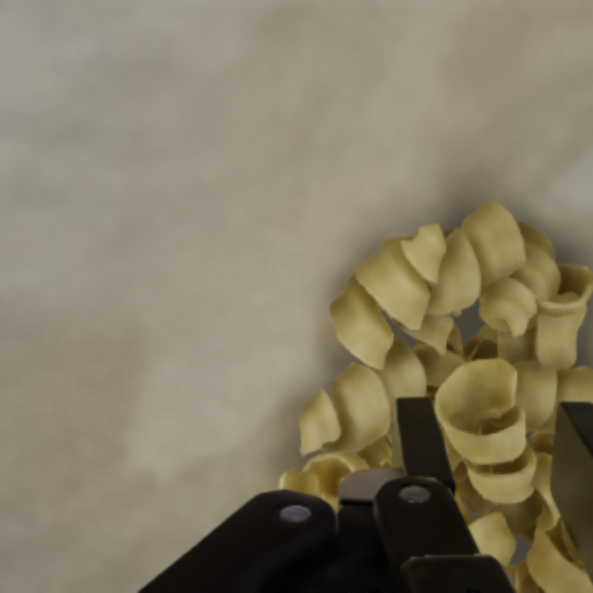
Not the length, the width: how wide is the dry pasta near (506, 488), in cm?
1.8
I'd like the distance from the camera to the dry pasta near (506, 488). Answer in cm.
19.8
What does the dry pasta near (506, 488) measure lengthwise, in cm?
3.6
